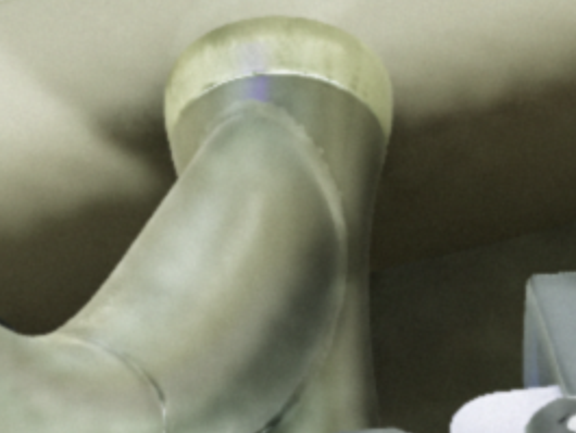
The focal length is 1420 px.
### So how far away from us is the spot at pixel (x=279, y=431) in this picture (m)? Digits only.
0.299

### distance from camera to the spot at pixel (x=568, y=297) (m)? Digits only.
0.158

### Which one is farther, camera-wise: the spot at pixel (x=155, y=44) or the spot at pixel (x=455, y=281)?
spot at pixel (x=455, y=281)

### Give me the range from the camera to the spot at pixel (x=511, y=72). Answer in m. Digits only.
0.386

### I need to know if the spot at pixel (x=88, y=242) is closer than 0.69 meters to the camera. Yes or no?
yes

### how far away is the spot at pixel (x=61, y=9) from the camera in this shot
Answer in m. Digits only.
0.367

